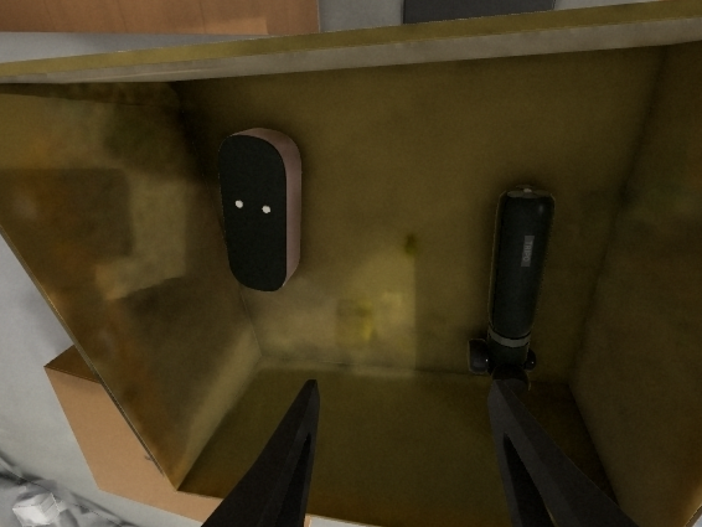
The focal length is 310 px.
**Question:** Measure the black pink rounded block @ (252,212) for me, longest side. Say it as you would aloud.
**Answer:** One hundred twelve millimetres

